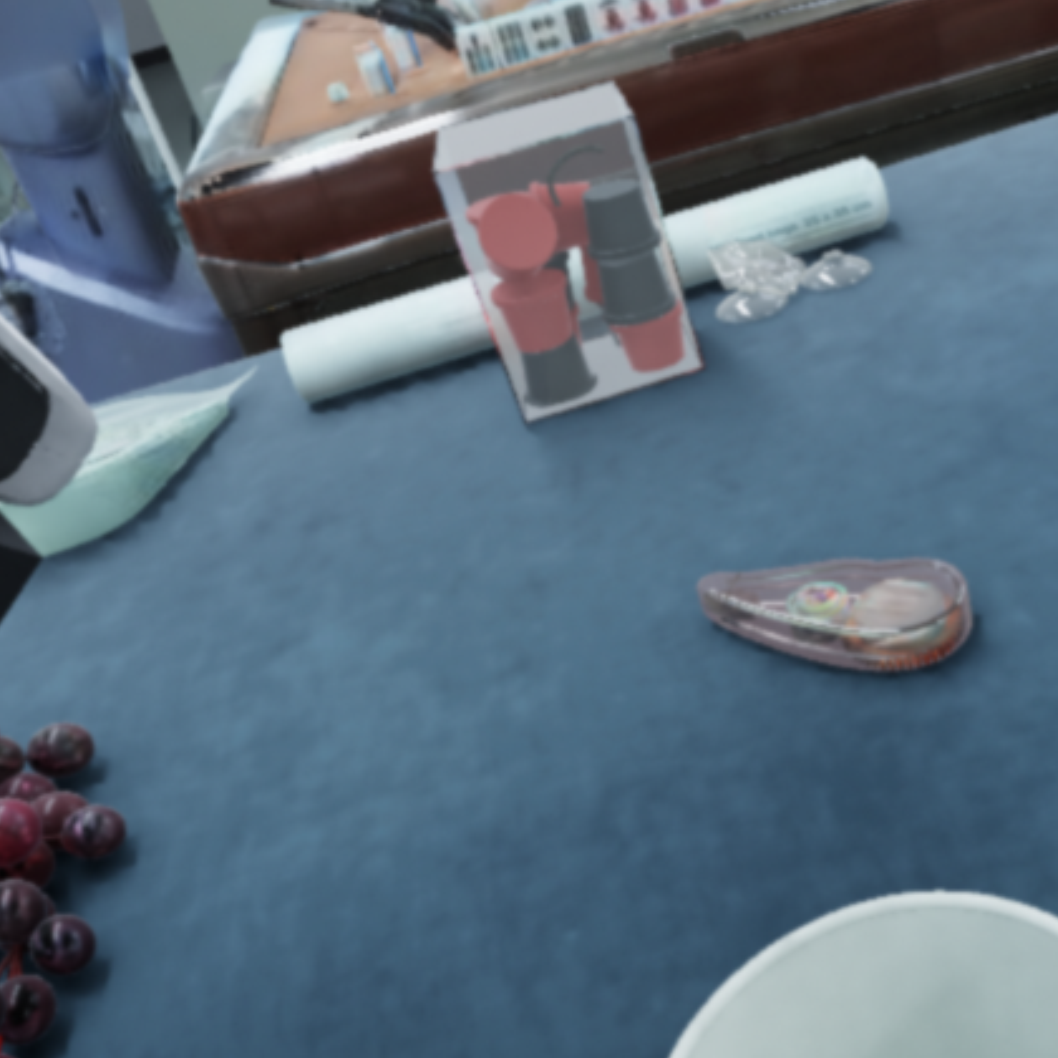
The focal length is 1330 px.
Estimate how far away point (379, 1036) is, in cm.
32.1
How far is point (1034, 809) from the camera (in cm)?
33.4
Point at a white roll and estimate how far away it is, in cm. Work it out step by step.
Pixel: (343, 351)
Endpoints: (375, 304), (397, 377)
Apparent span = √((397 − 375)² + (377 − 304)²) = 76 px
Physical span ≈ 3.7 cm
Distance from the camera = focal length × physical span / apparent span = 1330 × 3.7 / 76 = 64.8 cm
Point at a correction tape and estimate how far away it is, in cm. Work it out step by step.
Pixel: (875, 628)
Endpoints: (705, 614), (972, 614)
Apparent span = 972 − 705 = 267 px
Physical span ≈ 8.5 cm
Distance from the camera = focal length × physical span / apparent span = 1330 × 8.5 / 267 = 42.3 cm
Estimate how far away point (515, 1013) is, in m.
0.318
